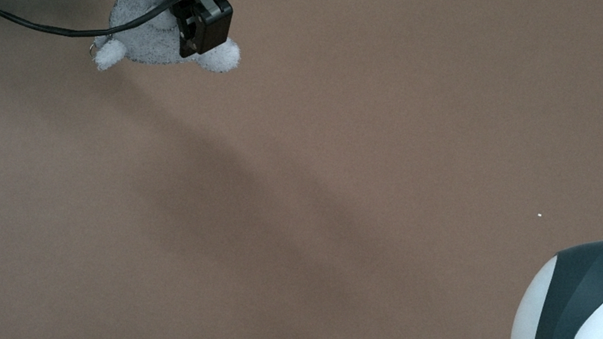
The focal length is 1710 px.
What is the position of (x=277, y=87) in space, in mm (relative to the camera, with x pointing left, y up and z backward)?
(23, 79, -1641)

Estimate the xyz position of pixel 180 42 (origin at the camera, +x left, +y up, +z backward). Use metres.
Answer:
(0.103, 0.108, -1.449)

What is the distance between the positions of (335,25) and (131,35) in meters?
0.30

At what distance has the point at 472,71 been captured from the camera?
167.4 cm

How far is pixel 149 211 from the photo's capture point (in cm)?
156.4

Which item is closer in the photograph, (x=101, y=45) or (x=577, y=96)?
(x=101, y=45)

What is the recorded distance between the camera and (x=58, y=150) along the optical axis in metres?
1.58

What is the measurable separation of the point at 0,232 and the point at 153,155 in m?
0.16

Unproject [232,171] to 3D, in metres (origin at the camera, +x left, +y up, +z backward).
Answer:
(0.065, -0.002, -1.592)

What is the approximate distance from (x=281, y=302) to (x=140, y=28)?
0.28 metres

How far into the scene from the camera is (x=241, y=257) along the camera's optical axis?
1.55 metres

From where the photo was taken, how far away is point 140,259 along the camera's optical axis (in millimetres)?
1540

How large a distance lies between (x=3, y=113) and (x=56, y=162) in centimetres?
7.1

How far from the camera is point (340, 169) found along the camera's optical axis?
1.61 meters

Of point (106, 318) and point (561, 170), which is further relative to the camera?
point (561, 170)

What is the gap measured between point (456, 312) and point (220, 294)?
0.21m

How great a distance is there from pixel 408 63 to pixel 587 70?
179 mm

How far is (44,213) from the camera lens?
1.55 metres

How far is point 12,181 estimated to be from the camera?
5.130 feet

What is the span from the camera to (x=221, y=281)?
1538 millimetres

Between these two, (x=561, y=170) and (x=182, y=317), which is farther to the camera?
(x=561, y=170)
